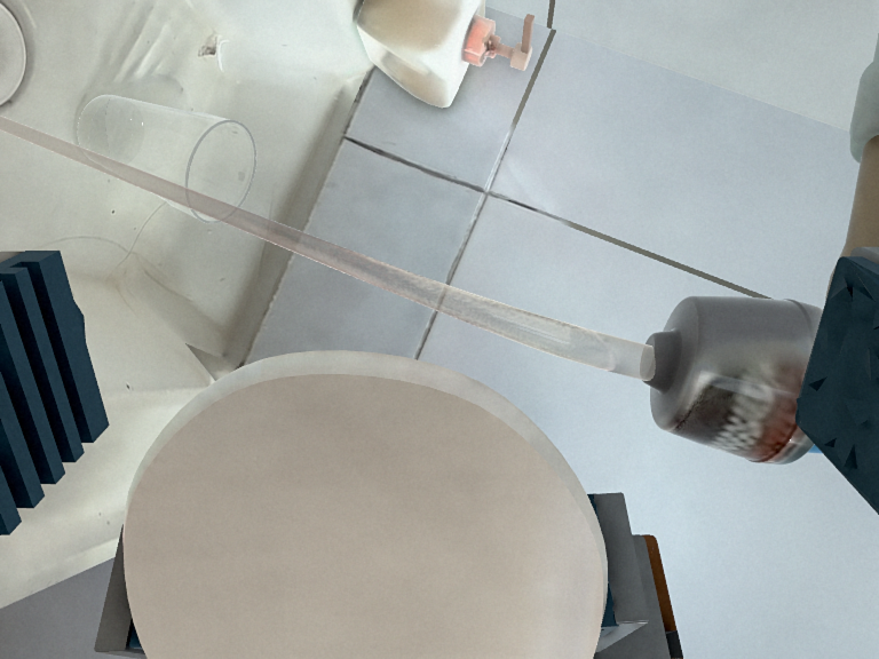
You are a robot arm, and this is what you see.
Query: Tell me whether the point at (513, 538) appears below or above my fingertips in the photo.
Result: below
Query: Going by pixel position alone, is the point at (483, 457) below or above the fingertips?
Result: below
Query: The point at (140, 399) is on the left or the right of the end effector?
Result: left
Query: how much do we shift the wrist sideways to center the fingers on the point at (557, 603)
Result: right: 0.8in
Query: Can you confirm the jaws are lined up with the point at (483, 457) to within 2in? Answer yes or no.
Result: yes
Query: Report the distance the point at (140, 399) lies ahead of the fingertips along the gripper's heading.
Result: 10.9in
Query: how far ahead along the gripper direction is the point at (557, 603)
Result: 0.4in
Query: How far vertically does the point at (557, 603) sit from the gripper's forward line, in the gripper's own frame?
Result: down: 2.2in
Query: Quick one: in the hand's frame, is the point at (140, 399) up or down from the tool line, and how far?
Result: down: 7.1in
